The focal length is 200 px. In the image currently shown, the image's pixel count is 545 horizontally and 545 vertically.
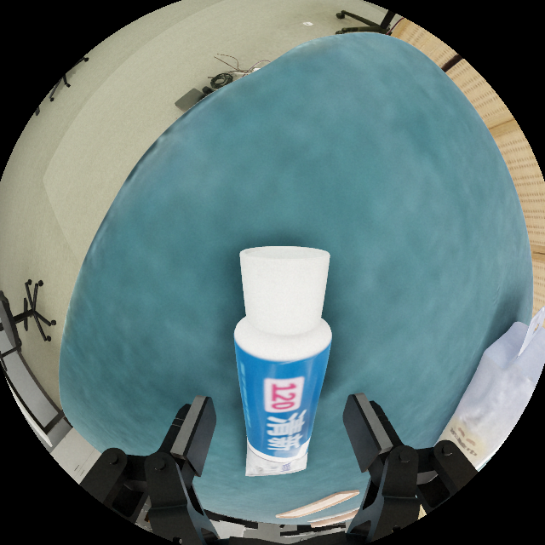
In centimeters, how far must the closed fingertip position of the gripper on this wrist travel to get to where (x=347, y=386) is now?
4.4

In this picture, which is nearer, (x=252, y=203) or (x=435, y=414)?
(x=252, y=203)

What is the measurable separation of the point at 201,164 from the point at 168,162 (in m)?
0.02

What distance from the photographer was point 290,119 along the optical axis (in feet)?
0.24

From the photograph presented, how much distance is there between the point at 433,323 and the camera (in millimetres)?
92

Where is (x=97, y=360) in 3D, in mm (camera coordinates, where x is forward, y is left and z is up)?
(100, 136, -68)

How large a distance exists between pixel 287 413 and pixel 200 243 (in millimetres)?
80

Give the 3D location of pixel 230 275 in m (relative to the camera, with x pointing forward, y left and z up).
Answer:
(0.087, 0.019, -0.001)

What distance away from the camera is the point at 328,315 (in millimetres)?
91

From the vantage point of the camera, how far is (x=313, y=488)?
13.4 cm

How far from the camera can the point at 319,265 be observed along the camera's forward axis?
0.05m

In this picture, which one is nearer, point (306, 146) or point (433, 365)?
point (306, 146)

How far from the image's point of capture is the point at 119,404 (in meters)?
0.11

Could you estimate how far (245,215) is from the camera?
8.3 cm

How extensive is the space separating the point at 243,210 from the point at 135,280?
0.223 feet

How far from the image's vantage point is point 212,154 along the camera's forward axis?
0.254 ft

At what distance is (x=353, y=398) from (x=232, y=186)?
0.11m

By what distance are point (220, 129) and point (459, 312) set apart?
18.3 centimetres

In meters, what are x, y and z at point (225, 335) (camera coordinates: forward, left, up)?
(0.093, 0.023, -0.031)

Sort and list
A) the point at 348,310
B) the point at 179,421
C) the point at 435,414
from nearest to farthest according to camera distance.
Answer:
1. the point at 179,421
2. the point at 348,310
3. the point at 435,414

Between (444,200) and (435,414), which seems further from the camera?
(435,414)

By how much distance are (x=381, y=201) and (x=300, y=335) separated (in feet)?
0.24

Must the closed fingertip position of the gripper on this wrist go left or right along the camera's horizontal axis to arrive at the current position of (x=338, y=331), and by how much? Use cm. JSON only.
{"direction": "right", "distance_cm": 2.9}

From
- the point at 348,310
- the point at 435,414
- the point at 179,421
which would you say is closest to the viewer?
the point at 179,421

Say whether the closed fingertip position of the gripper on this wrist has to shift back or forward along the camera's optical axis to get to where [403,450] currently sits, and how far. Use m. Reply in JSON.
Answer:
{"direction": "back", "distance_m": 0.044}

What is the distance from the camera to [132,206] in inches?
3.20

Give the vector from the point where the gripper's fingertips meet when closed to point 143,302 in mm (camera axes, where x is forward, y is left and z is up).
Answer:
(9, 74, 53)
